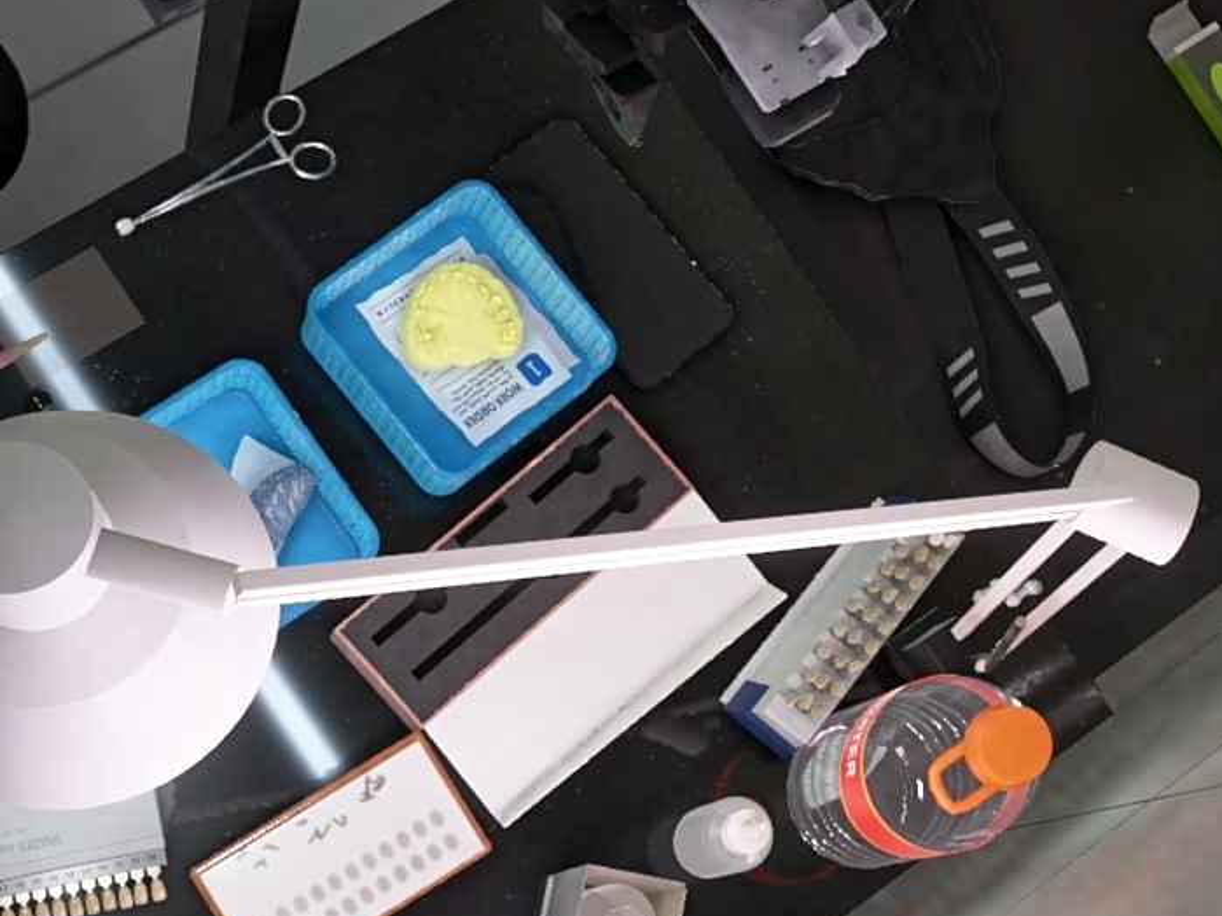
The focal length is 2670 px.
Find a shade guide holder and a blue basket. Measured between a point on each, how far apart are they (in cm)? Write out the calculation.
Shade guide holder: at (874, 575), depth ≈ 154.1 cm
Blue basket: at (359, 374), depth ≈ 146.7 cm
Difference across the image ≈ 30.5 cm
Depth difference = 154.1 - 146.7 = 7.4 cm
Distance = sqrt(difference across the image^2 + depth difference^2) = sqrt(30.5^2 + 7.4^2) = 31.4 cm
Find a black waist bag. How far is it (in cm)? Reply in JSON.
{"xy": [887, 140], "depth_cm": 168.5}
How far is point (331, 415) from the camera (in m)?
1.520
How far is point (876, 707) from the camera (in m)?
1.413
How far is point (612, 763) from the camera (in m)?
1.527
